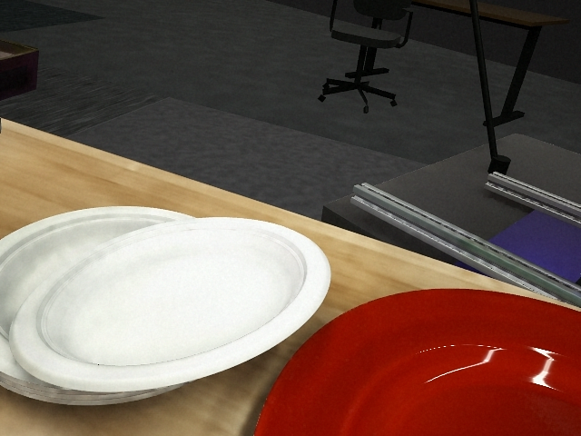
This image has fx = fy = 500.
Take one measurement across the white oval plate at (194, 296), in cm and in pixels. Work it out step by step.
True span ≈ 14.8 cm
Edge pixels: (9, 343), (329, 263)
Apparent span = √((329 - 9)² + (343 - 263)²) = 330 px
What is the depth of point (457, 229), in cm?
60.1
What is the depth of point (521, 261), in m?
0.551
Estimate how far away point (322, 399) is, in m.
0.220
